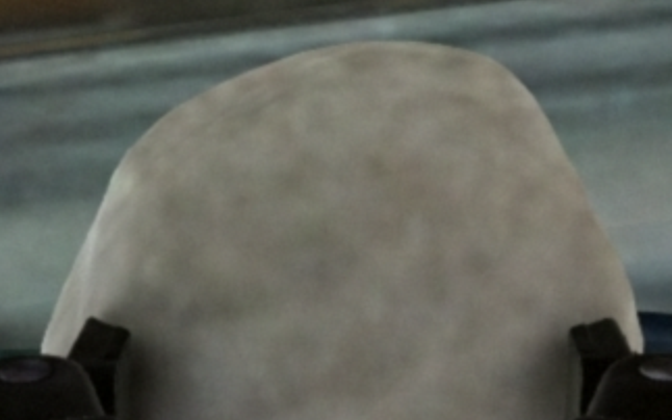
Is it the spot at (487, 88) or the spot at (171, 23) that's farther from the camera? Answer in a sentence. The spot at (171, 23) is the more distant one.
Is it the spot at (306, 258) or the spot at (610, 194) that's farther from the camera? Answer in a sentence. The spot at (610, 194) is the more distant one.
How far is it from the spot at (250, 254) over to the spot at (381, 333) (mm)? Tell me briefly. approx 16 mm
